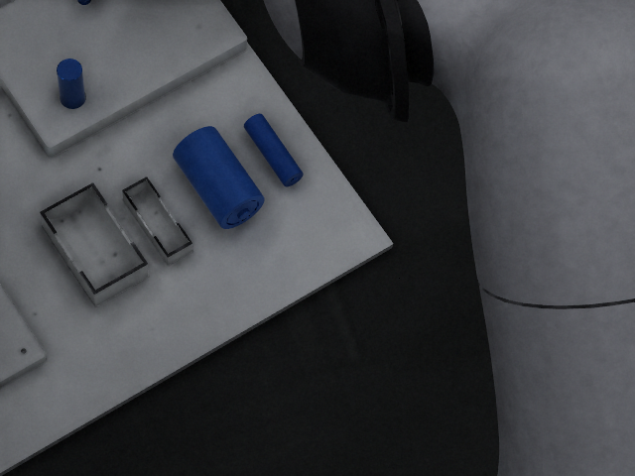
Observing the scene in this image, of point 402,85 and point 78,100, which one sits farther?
point 78,100

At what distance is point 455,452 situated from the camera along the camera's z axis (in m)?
1.350

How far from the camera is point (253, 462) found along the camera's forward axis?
4.400 feet

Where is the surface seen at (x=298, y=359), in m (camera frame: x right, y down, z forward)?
(-0.012, 0.075, 1.370)

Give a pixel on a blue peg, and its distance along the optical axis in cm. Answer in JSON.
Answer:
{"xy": [73, 85], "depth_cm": 138.7}

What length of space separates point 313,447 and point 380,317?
0.316 feet

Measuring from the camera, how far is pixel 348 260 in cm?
139.3

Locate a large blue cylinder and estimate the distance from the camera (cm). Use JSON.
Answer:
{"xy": [215, 158], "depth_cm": 138.2}

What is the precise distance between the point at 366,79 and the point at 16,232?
1.770 ft

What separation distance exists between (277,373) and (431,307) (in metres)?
0.107

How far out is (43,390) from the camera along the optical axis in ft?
4.420

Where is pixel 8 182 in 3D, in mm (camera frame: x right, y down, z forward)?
(-196, -35, 1404)

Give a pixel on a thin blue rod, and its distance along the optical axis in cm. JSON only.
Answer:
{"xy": [257, 122], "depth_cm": 141.4}

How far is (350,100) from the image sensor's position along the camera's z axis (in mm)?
1447

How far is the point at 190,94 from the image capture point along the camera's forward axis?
143.7 centimetres

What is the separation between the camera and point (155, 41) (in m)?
1.436

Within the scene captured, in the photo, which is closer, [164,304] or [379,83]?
[379,83]

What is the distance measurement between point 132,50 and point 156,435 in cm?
25.9

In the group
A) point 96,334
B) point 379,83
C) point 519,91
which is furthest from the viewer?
point 96,334

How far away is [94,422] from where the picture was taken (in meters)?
1.347
